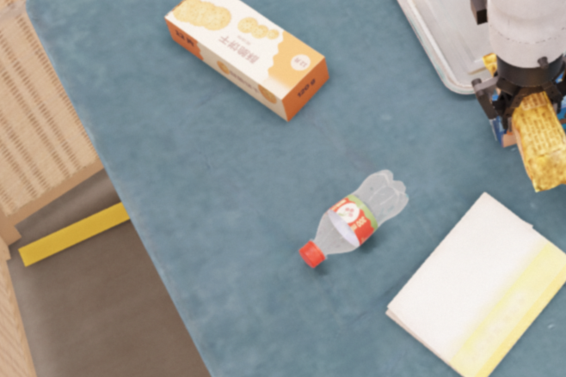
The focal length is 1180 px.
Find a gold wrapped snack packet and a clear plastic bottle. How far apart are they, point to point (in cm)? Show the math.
Gold wrapped snack packet: at (551, 170), depth ~ 139.4 cm
Clear plastic bottle: at (332, 234), depth ~ 144.2 cm
Gap across the image ~ 27.2 cm
Depth gap = 144.2 - 139.4 = 4.8 cm
Straight-line distance = sqrt(gap across the image**2 + depth gap**2) = sqrt(27.2**2 + 4.8**2) = 27.6 cm
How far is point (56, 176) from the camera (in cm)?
234.0
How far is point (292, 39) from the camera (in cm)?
158.9
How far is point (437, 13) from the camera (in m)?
1.653
